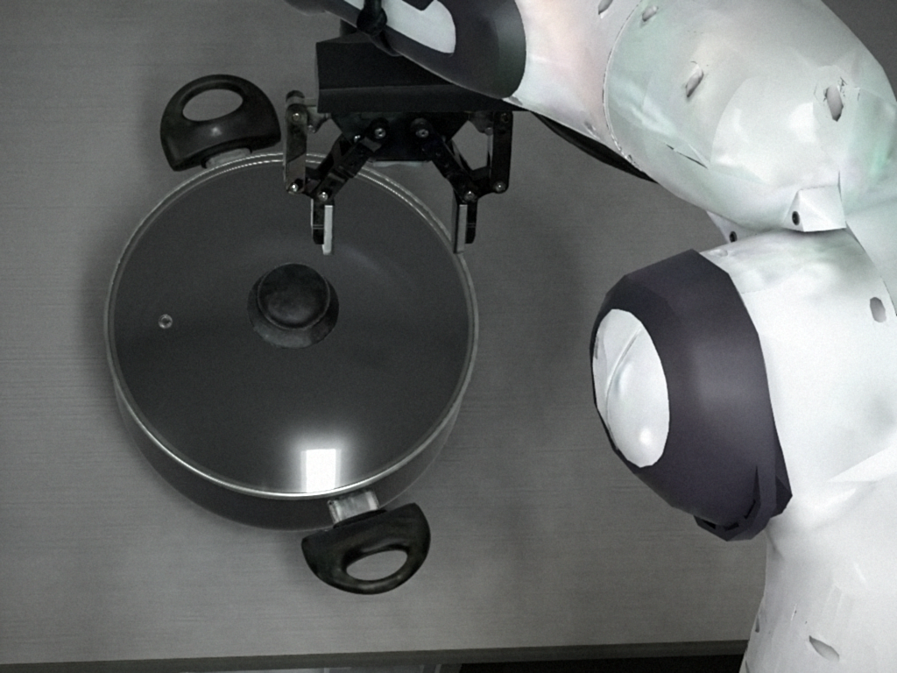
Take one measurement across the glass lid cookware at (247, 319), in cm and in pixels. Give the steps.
Actual span ≈ 24.6 cm
Opposite edges: (106, 295), (475, 359)
Span in pixels = √((475 - 106)² + (359 - 295)²) = 375 px
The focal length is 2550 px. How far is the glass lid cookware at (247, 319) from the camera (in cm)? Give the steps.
Depth = focal length · actual span / span in pixels = 2550 · 24.6 / 375 = 167.3 cm
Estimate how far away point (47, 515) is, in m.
1.734
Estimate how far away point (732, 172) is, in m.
1.082
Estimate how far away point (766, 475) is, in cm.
104.2
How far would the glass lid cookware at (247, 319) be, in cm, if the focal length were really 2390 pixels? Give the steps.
Depth = focal length · actual span / span in pixels = 2390 · 24.6 / 375 = 156.8 cm
